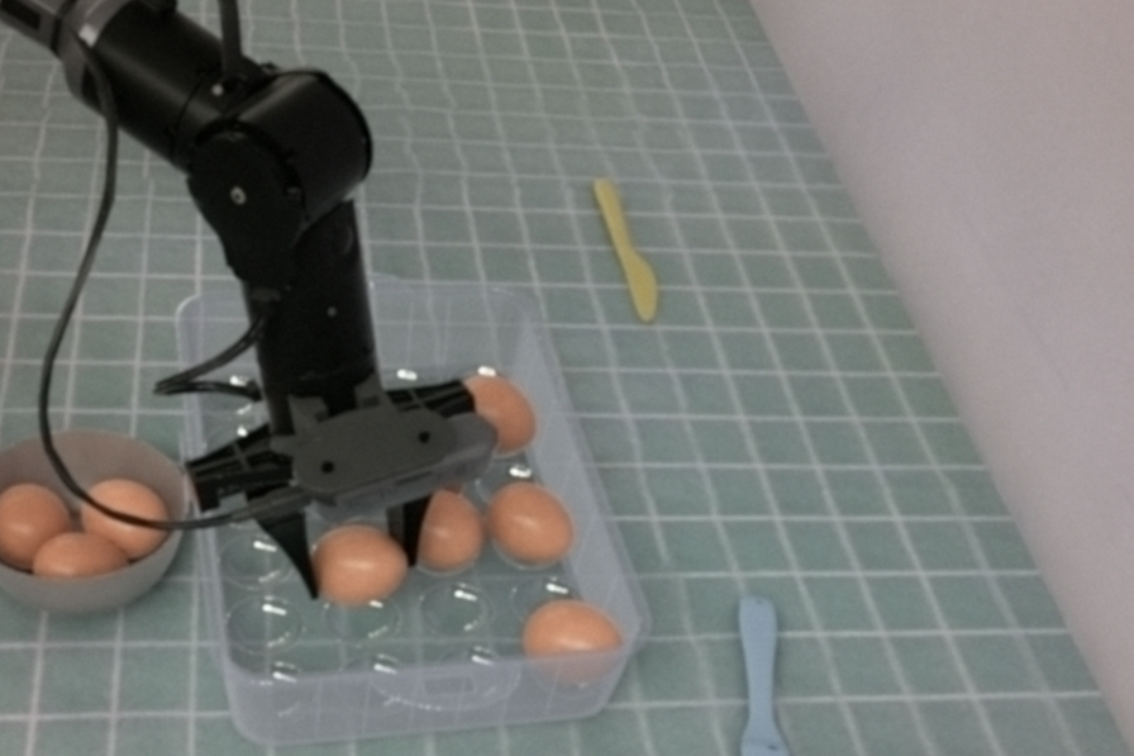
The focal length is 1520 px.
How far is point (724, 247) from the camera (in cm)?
113.8
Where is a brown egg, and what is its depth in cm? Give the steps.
Location: (377, 566)
Edges: (350, 526), (369, 602)
Apparent span = sqrt((369 - 350)**2 + (602 - 526)**2) = 78 px
Real span ~ 4.1 cm
Distance = focal length * real span / apparent span = 1520 * 4.1 / 78 = 79.9 cm
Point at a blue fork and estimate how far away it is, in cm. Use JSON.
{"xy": [756, 624], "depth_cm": 85.9}
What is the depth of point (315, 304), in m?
0.668
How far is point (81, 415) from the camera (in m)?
0.928
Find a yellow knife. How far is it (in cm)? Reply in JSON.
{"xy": [647, 295], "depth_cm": 107.8}
